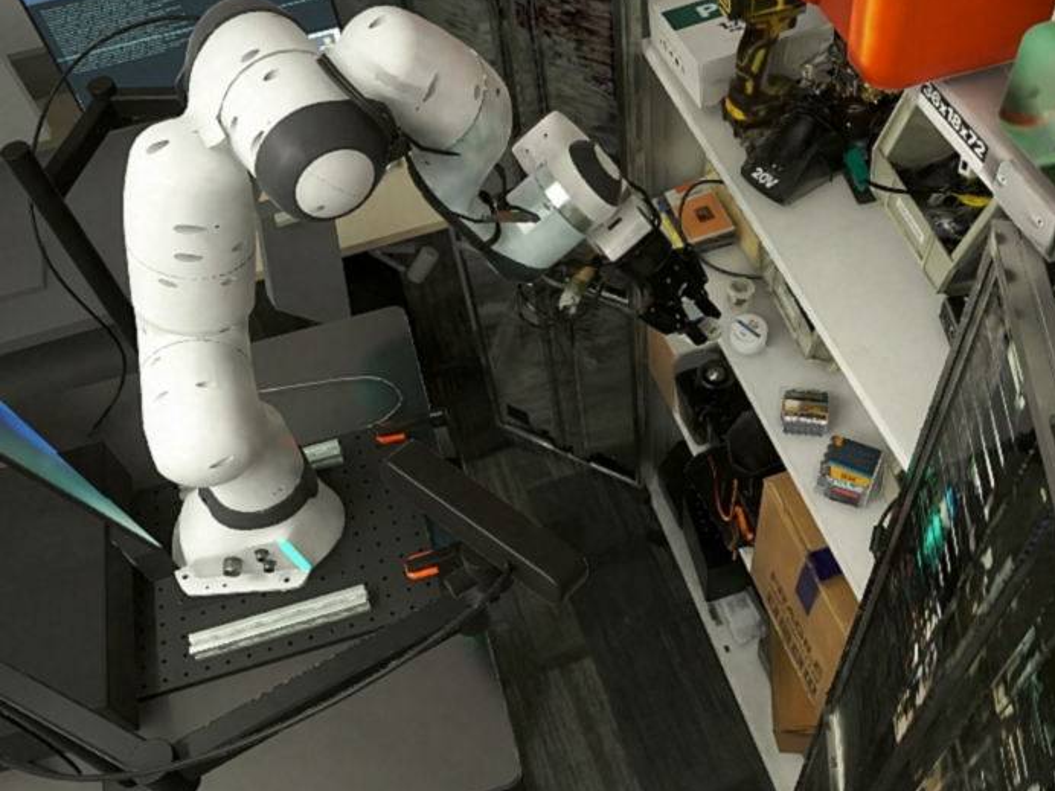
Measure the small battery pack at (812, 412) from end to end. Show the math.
True span ≈ 7.8 cm
Edges: (777, 409), (833, 414)
Span in pixels = √((833 − 777)² + (414 − 409)²) = 56 px
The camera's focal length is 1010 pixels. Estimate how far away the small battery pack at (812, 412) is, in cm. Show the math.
Distance = focal length × true span / span in pixels = 1010 × 7.8 / 56 = 140.7 cm
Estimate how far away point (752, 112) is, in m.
1.324
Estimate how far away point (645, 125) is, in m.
1.631
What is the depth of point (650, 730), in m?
2.289
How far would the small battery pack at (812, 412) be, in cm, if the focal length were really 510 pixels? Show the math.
Distance = focal length × true span / span in pixels = 510 × 7.8 / 56 = 71.0 cm
